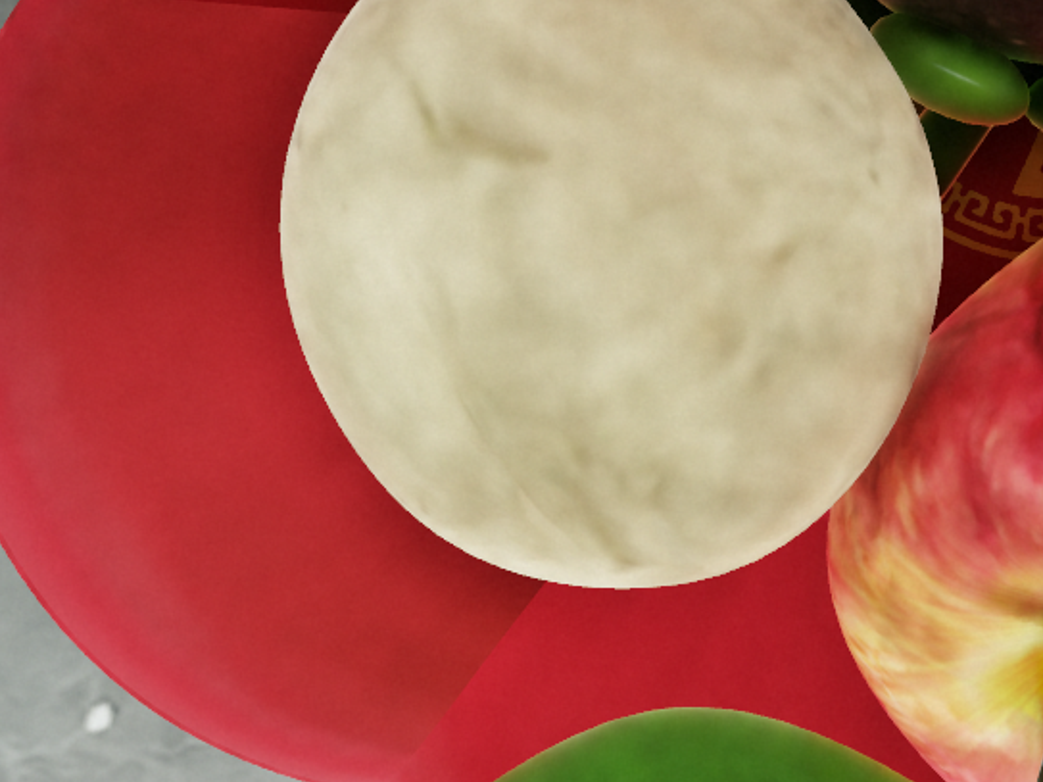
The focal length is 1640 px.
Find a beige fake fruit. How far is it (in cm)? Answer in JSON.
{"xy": [625, 364], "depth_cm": 14.0}
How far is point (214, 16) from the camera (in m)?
0.17
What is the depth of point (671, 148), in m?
0.14
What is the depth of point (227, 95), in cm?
18.0
